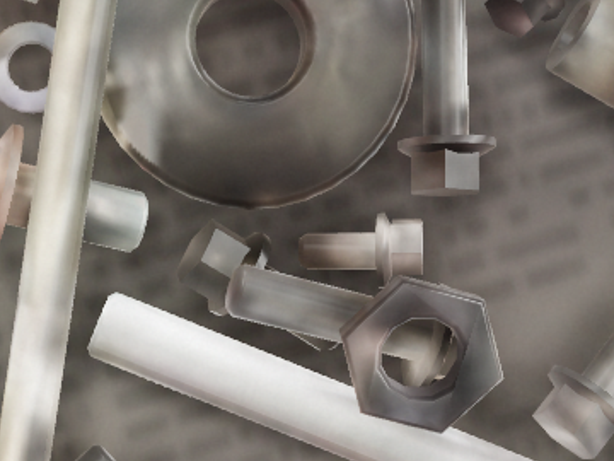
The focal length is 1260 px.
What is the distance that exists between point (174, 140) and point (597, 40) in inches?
2.02

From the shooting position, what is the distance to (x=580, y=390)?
0.15 meters

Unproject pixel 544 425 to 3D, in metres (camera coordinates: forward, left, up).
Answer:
(0.160, -0.030, -0.024)

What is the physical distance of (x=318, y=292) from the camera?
5.74 inches

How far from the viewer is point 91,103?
141 mm

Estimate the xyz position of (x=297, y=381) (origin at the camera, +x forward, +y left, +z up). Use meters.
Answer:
(0.153, 0.001, -0.018)

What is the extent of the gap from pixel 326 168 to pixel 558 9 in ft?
0.11

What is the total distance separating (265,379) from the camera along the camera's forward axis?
0.498 ft

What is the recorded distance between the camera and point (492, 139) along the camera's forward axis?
15.3 centimetres

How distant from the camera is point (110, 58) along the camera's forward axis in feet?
0.48

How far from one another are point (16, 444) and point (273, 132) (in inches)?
1.85

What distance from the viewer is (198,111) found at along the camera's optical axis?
0.15 metres

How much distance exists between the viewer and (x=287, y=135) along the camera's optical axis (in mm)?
148

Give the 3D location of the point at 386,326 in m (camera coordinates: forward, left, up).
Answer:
(0.140, -0.009, -0.011)

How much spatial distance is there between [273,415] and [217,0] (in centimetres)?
5.2

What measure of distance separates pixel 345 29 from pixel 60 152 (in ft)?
0.12

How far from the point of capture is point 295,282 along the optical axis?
145mm

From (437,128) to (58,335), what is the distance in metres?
0.05
